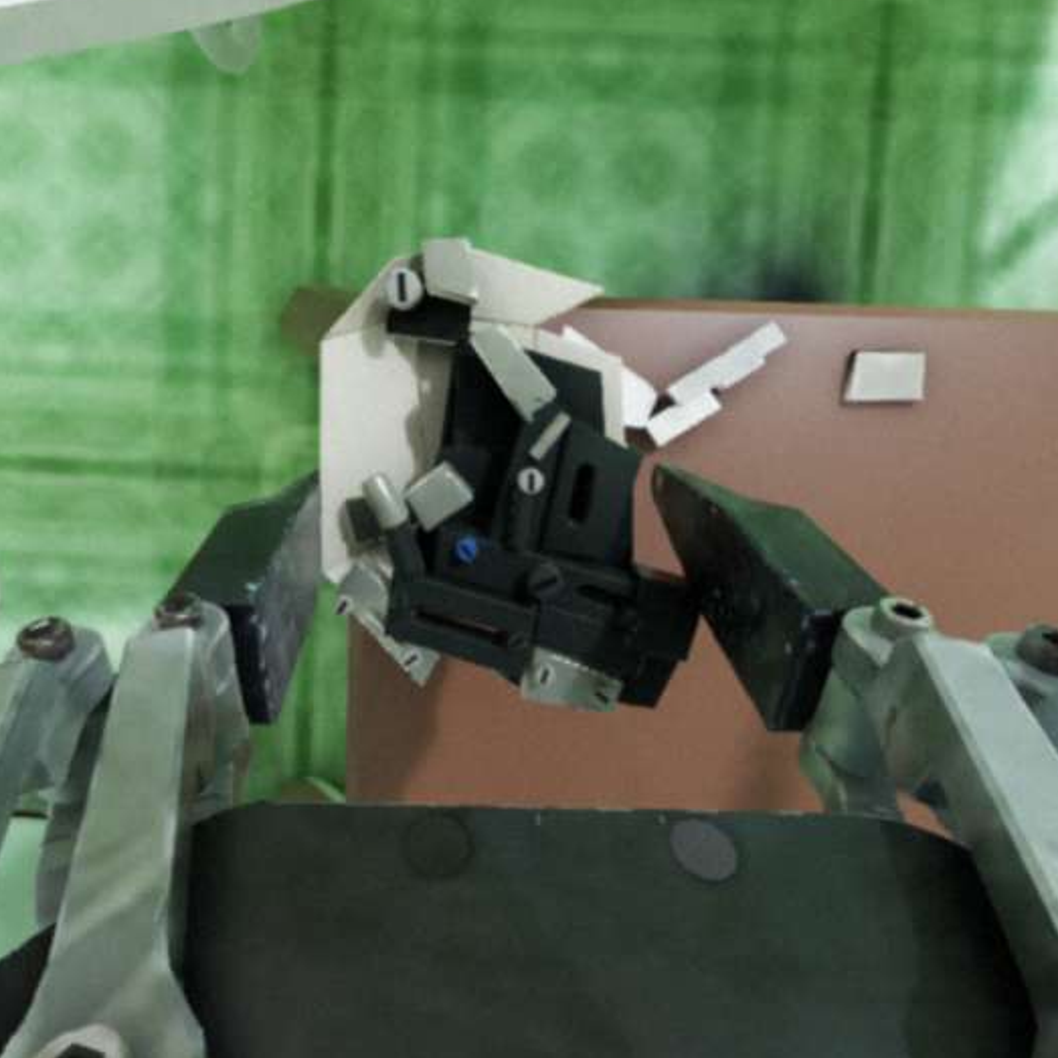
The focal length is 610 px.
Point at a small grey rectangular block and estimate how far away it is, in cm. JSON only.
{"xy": [864, 377], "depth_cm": 19.0}
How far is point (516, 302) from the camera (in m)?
0.12
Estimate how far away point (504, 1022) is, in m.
0.04
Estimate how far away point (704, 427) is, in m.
0.20
